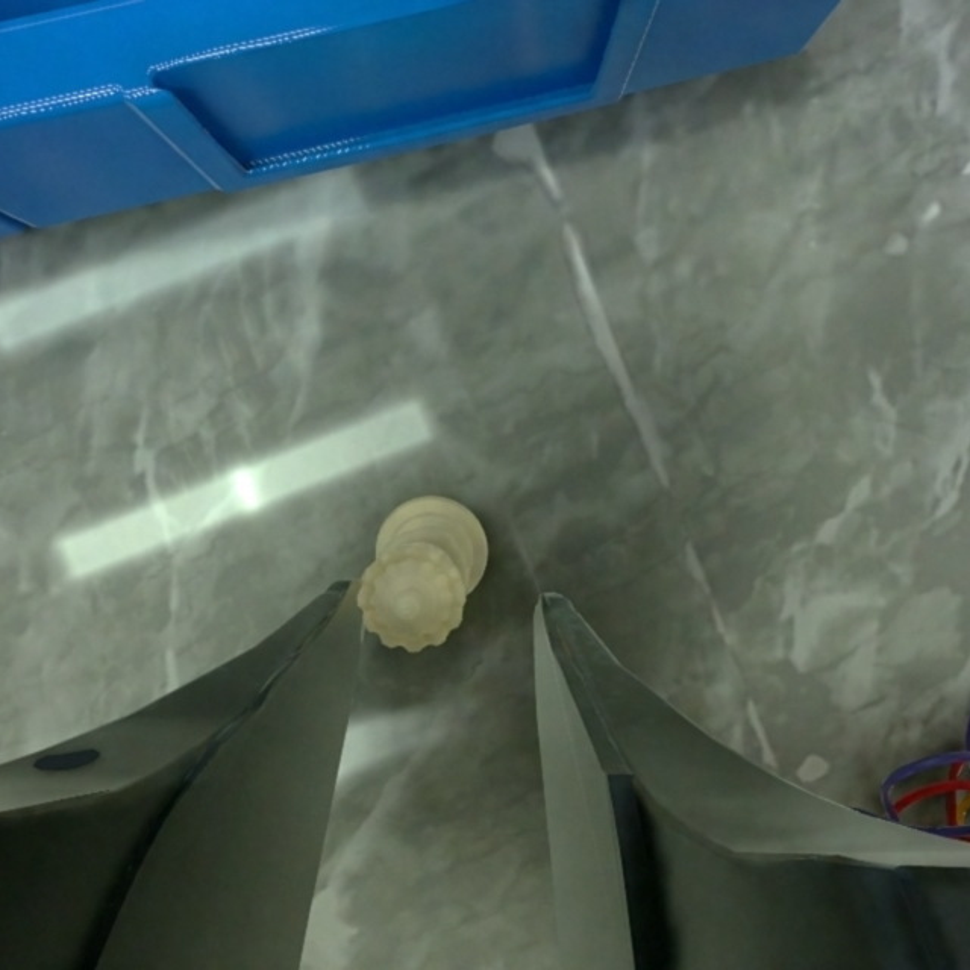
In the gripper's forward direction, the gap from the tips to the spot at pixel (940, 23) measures 0.104 meters.
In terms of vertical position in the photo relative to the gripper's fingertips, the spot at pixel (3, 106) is further up.
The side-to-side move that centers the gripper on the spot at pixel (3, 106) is 0.058 meters left.
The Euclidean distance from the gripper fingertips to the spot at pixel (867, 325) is 0.113 meters.
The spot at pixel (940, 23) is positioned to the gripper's right.
